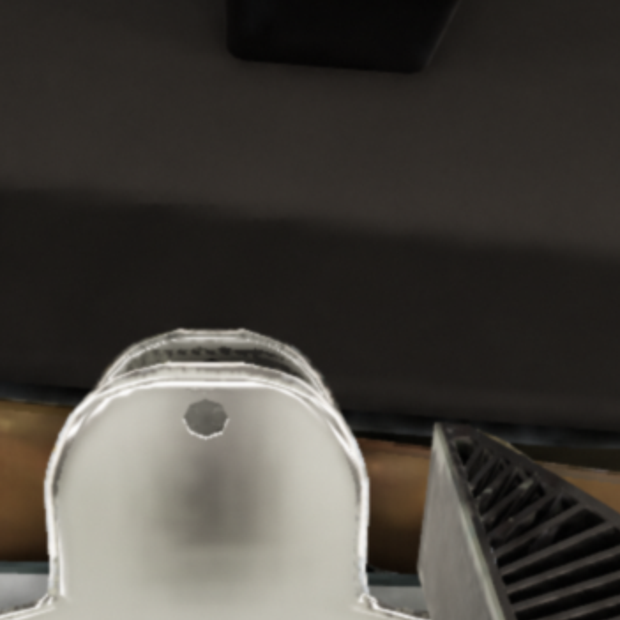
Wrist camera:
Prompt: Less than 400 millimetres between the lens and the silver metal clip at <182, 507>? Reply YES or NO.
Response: YES.

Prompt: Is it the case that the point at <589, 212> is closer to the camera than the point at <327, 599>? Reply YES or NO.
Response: NO.

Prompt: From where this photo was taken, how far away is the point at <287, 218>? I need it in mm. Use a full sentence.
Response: The scene depth at the point at <287, 218> is 754 millimetres.

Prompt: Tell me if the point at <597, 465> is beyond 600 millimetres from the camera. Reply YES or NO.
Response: YES.

